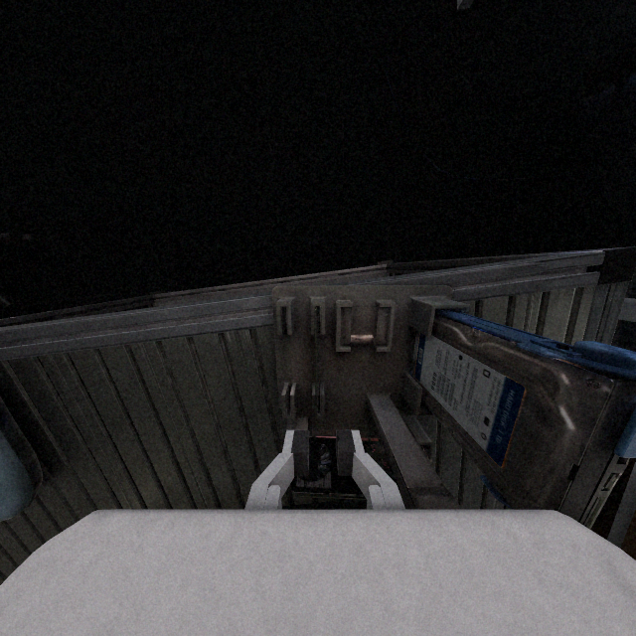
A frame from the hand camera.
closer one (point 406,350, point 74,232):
point 406,350
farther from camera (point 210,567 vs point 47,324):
point 47,324
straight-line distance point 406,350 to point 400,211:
976 millimetres
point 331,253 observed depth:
1002 millimetres
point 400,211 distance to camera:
954 millimetres
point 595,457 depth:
88 millimetres
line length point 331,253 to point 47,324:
939 millimetres
